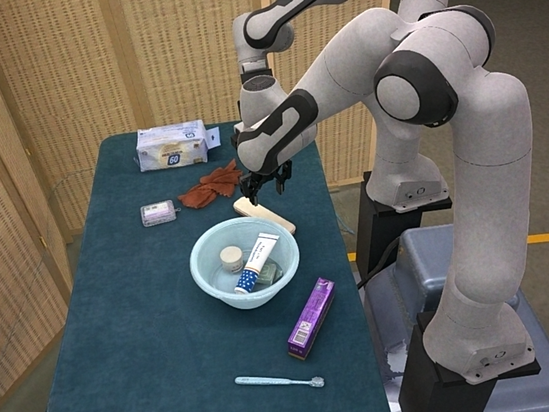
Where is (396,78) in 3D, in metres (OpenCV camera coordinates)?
(0.162, -0.168, 0.713)

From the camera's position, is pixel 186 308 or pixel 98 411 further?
pixel 186 308

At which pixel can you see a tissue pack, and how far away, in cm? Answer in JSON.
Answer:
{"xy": [187, 141], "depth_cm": 161.3}

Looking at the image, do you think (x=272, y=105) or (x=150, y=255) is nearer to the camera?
(x=272, y=105)

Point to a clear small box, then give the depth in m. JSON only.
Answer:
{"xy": [156, 217], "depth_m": 1.474}

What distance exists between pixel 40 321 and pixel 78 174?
2.111 ft

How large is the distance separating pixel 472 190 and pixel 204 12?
1.434 metres

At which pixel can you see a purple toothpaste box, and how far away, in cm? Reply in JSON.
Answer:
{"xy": [300, 348], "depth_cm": 113.3}

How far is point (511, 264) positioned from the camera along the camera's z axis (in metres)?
0.822

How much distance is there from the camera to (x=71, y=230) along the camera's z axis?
8.248 ft

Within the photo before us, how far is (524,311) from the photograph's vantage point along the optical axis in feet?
5.406

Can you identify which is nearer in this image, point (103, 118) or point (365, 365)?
point (365, 365)

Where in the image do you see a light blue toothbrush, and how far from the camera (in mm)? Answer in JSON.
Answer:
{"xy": [244, 380], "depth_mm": 1124}

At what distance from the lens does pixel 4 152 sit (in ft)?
5.626

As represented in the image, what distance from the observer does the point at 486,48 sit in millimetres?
773

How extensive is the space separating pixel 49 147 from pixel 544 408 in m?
1.959

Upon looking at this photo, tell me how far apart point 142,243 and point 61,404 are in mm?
457

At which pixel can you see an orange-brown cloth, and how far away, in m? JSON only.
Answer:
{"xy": [206, 196], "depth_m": 1.537}

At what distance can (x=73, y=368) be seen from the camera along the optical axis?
1177 mm

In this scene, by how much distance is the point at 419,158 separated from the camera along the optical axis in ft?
4.701

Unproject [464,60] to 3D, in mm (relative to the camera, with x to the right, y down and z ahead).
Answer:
(258, -198, 732)

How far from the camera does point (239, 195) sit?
1556mm
